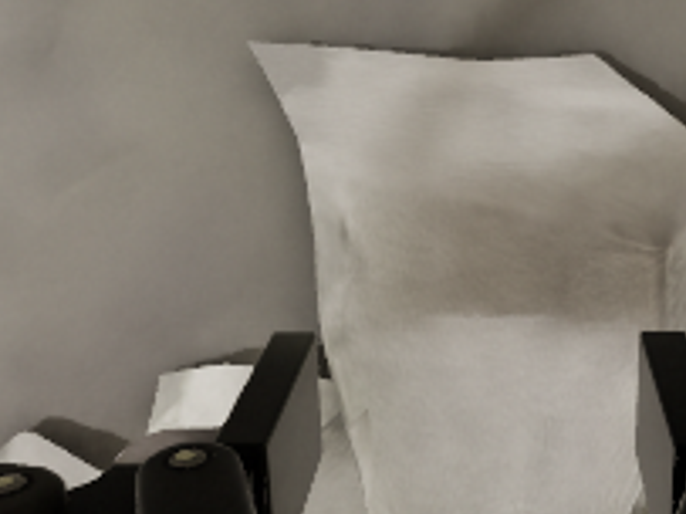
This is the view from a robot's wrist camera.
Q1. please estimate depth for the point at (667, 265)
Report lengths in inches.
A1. It's 9.0 in away.

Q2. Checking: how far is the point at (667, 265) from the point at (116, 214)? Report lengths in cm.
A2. Estimated: 12.5 cm.

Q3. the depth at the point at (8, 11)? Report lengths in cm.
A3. It's roughly 22.1 cm from the lens.

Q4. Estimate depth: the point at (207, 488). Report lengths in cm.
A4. Close to 11.6 cm.

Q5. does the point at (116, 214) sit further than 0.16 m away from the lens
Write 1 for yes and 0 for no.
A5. 1

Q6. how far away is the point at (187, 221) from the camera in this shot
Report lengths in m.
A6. Roughly 0.238 m.

